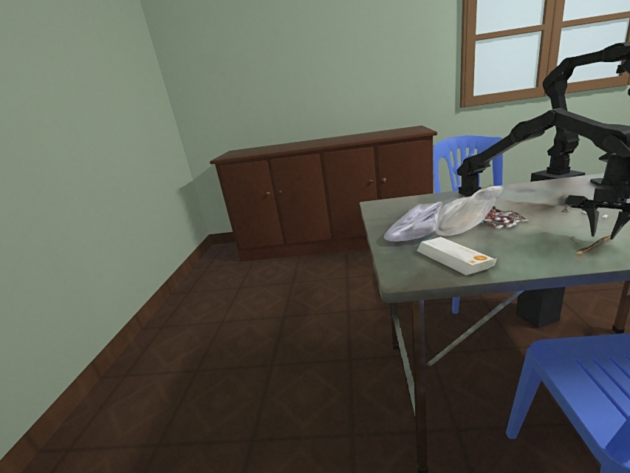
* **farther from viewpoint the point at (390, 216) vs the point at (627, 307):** the point at (627, 307)
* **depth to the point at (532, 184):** 1.3 m
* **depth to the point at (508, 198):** 1.2 m
